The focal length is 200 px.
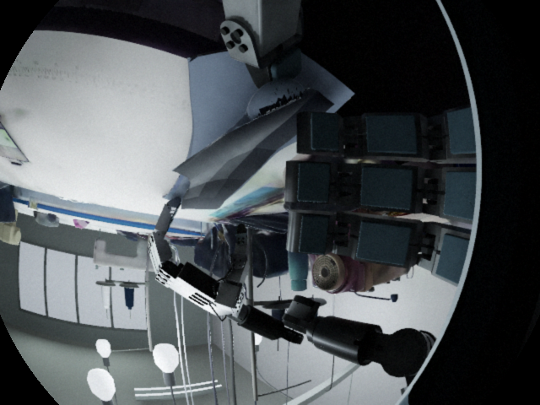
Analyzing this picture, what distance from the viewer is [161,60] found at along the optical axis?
106 millimetres

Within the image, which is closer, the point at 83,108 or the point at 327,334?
the point at 83,108

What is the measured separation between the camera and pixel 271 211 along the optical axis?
0.527m

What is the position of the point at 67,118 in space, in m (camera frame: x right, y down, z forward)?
(-0.229, -0.095, 0.129)

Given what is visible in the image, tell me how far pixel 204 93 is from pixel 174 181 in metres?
0.227

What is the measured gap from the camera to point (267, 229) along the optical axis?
2.020 ft

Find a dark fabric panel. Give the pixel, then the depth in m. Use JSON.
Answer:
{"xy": [279, 112], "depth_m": 0.117}

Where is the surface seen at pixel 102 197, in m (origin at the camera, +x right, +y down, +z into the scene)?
(-0.425, -0.014, 0.388)

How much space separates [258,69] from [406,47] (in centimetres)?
22.0

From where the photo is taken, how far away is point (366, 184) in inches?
4.07

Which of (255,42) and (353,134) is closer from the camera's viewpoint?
(255,42)

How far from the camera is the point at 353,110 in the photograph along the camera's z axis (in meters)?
0.278

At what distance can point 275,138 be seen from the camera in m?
0.176

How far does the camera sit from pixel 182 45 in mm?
108

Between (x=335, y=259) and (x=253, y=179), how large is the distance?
26.6 cm

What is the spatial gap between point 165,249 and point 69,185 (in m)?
0.312

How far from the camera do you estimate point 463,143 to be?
0.200 ft

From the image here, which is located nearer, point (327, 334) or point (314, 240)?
point (314, 240)
